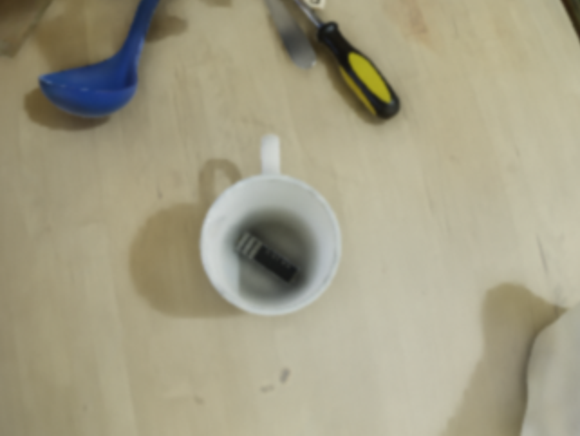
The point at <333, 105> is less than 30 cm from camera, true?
No.
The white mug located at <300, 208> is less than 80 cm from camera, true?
Yes.
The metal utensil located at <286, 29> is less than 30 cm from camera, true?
No.
